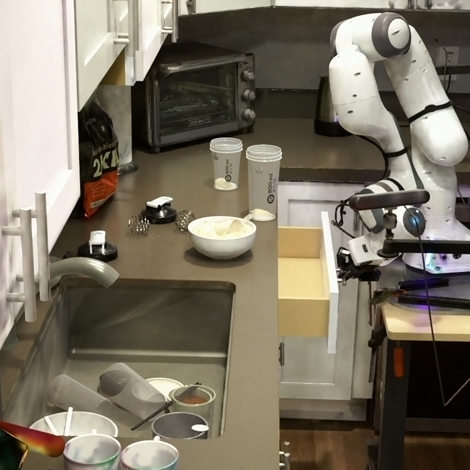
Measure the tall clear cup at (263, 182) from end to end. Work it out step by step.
True size ≈ 20.1 cm
Opposite edges: (263, 144), (263, 220)
Size in pixels = 220 - 144 = 76 px
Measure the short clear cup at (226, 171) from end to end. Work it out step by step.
True size ≈ 15.5 cm
Opposite edges: (226, 137), (226, 190)
Size in pixels = 190 - 137 = 53 px
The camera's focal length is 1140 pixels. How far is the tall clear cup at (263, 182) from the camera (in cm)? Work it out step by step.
Distance from the camera = focal length × true size / size in pixels = 1140 × 20.1 / 76 = 301.5 cm
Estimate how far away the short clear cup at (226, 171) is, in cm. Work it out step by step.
Distance from the camera = focal length × true size / size in pixels = 1140 × 15.5 / 53 = 333.4 cm
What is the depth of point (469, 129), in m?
3.967
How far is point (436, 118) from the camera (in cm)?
275.5
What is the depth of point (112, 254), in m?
2.693
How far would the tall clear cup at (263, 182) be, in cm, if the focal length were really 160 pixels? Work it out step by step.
Distance from the camera = focal length × true size / size in pixels = 160 × 20.1 / 76 = 42.3 cm
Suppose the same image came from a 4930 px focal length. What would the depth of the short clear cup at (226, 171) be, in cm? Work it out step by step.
Distance from the camera = focal length × true size / size in pixels = 4930 × 15.5 / 53 = 1441.8 cm
